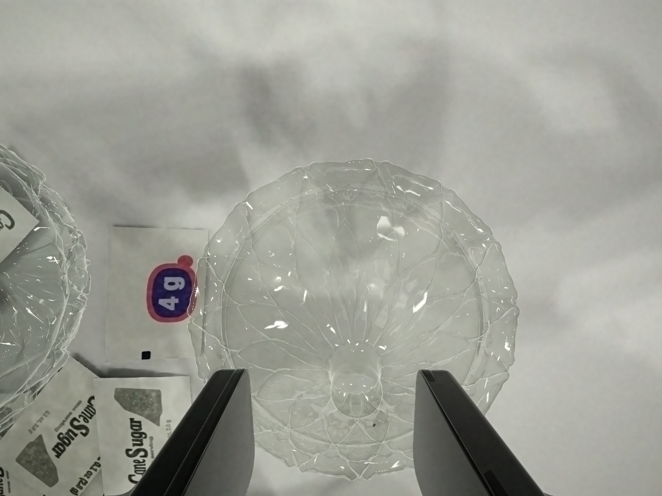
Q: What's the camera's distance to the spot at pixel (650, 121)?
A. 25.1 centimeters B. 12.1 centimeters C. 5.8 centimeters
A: B
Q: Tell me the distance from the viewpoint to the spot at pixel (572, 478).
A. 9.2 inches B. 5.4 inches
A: B
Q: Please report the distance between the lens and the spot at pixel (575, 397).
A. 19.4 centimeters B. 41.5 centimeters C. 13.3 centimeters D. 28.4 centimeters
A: C
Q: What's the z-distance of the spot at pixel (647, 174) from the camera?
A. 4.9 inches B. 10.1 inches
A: A
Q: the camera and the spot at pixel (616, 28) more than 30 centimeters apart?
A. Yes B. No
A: B
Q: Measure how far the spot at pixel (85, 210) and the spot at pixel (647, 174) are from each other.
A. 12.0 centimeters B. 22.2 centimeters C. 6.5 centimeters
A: B
